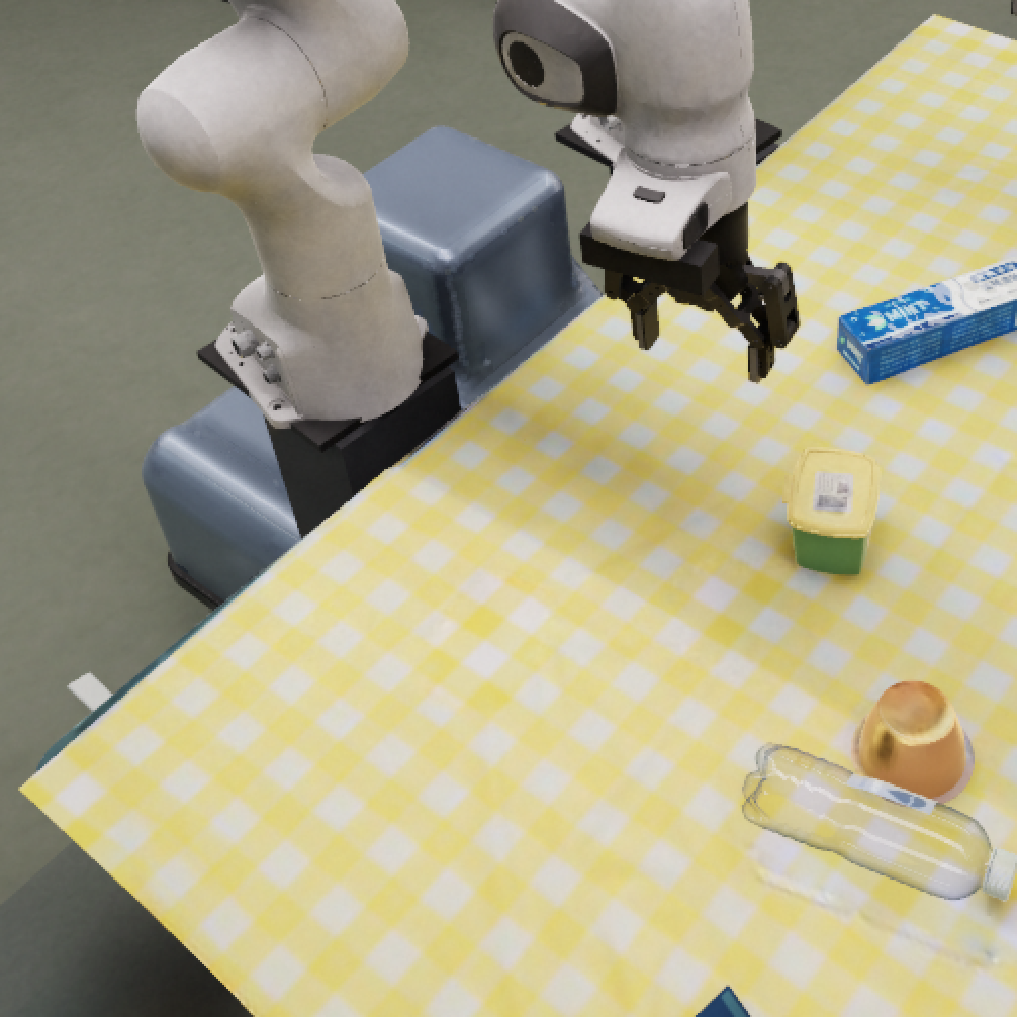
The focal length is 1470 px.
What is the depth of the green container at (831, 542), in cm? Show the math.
Physical span ≈ 10.3 cm
Edge pixels: (818, 572), (838, 448)
Span in the image = √((838 - 818)² + (572 - 448)²) = 126 px
Distance from the camera = focal length · physical span / span in the image = 1470 · 10.3 / 126 = 120.2 cm
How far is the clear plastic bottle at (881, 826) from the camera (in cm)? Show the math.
Physical span ≈ 16.6 cm
Edge pixels: (748, 774), (986, 868)
Span in the image = √((986 - 748)² + (868 - 774)²) = 256 px
Distance from the camera = focal length · physical span / span in the image = 1470 · 16.6 / 256 = 95.3 cm
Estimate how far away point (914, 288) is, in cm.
148.4
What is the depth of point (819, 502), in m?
1.189
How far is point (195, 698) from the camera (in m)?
1.160
